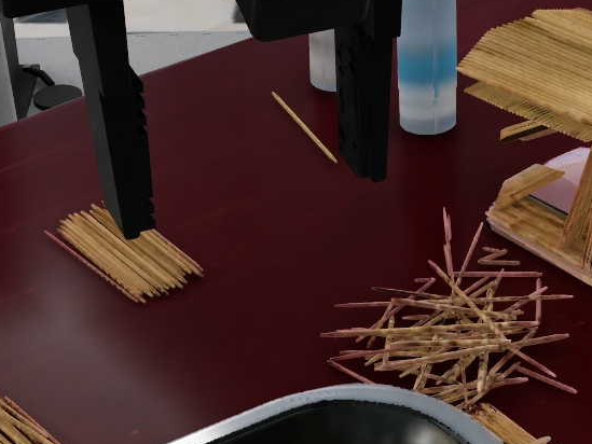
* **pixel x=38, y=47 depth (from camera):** 1.250 meters.
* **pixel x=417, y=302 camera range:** 0.663 meters.
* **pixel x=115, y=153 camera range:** 0.452 meters.
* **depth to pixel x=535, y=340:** 0.657 meters.
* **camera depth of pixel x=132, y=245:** 0.720 meters.
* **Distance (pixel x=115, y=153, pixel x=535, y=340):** 0.240 meters.
